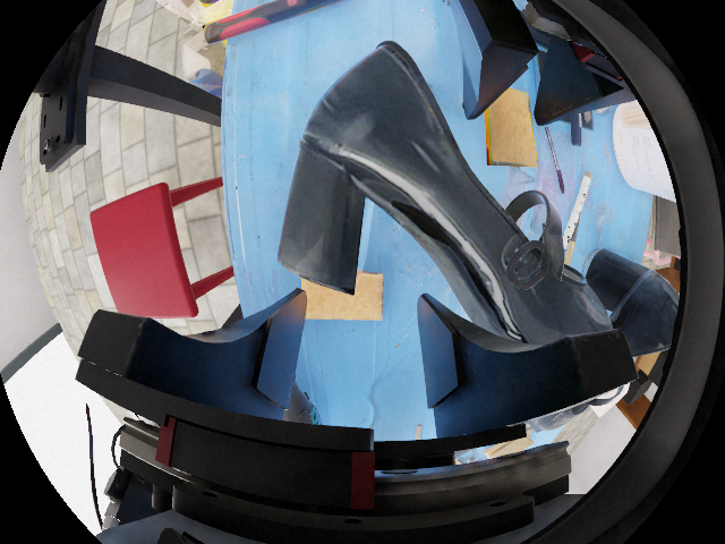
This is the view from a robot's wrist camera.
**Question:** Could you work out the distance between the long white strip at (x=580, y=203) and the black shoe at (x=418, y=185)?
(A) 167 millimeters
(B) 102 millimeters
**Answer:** (A) 167 millimeters

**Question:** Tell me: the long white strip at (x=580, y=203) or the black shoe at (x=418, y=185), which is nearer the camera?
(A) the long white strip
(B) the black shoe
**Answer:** (B) the black shoe

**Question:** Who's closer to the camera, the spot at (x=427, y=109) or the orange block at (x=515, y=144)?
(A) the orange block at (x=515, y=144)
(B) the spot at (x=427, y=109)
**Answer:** (B) the spot at (x=427, y=109)

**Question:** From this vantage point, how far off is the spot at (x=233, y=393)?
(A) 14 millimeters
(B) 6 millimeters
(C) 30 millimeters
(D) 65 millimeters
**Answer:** (D) 65 millimeters

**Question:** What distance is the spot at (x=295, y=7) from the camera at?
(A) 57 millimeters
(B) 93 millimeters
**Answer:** (B) 93 millimeters

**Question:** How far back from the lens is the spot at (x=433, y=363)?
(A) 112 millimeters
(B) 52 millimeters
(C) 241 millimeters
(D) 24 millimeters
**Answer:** (A) 112 millimeters

